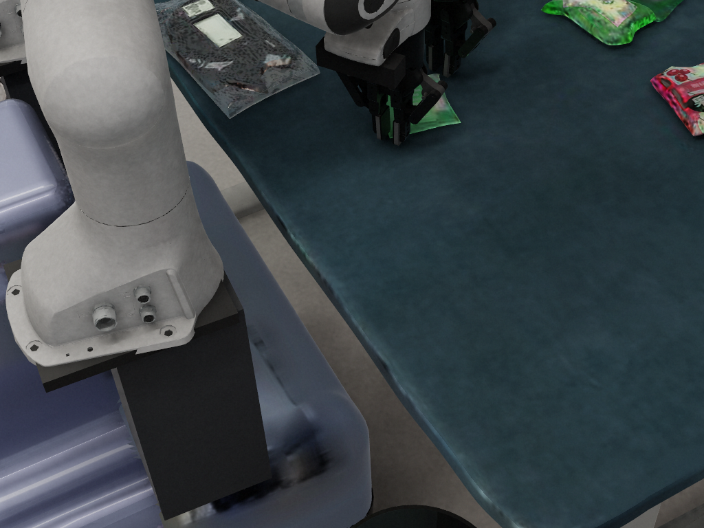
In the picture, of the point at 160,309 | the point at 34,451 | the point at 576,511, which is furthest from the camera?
the point at 34,451

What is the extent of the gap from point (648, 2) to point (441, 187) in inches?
16.71

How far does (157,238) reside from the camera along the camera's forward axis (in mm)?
1128

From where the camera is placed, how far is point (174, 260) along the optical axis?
1.147 meters

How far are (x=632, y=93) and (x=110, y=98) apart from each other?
29.03 inches

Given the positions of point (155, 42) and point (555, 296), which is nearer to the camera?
point (155, 42)

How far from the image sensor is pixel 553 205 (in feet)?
4.289

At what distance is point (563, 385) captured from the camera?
115.0cm

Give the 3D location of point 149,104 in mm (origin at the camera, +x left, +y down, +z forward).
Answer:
(157, -124, 926)

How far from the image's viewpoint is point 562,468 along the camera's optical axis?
3.572ft

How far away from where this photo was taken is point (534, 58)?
1474 millimetres

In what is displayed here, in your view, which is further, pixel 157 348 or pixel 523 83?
pixel 523 83

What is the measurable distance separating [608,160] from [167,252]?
52.2 centimetres

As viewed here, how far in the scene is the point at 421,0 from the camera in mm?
1201

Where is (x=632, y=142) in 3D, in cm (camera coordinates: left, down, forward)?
(-32.1, -13.9, 136.8)

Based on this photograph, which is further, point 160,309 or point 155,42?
point 160,309

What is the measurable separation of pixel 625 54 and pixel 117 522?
33.43 inches

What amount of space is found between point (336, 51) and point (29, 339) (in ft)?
1.383

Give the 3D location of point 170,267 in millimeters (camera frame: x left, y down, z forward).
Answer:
(174, 3, 1144)

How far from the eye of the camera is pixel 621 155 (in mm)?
1356

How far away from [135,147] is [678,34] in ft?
2.567

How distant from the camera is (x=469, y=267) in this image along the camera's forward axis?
125.3cm

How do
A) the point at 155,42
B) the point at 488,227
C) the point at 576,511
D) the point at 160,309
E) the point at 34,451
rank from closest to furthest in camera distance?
the point at 155,42
the point at 576,511
the point at 160,309
the point at 488,227
the point at 34,451
